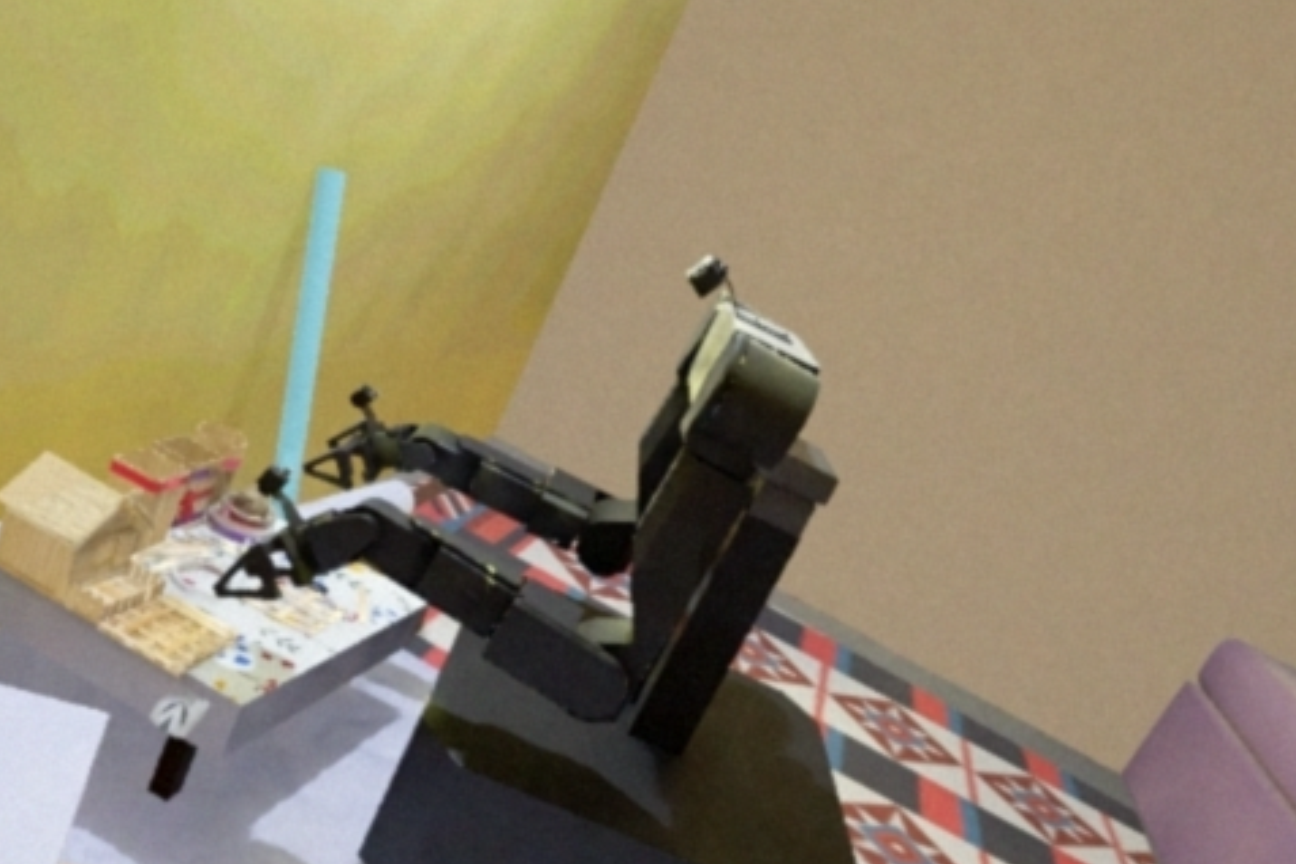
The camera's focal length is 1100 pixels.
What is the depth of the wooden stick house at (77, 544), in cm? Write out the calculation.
Real size ~ 13.9 cm
Edge pixels: (48, 594), (111, 489)
Apparent size = sqrt((111 - 48)**2 + (594 - 489)**2) = 122 px
Distance = focal length * real size / apparent size = 1100 * 13.9 / 122 = 125.3 cm
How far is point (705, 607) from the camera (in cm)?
143.0
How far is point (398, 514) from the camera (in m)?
1.280
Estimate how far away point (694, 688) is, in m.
1.467
